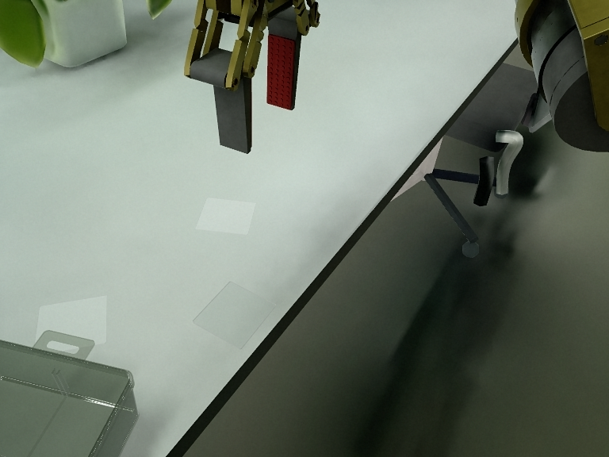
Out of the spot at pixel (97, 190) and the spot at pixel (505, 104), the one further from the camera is the spot at pixel (505, 104).
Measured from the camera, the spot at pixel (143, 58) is 73.5 cm away.
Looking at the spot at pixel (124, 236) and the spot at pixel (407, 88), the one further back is the spot at pixel (407, 88).
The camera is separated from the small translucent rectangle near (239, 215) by 49.0 cm.
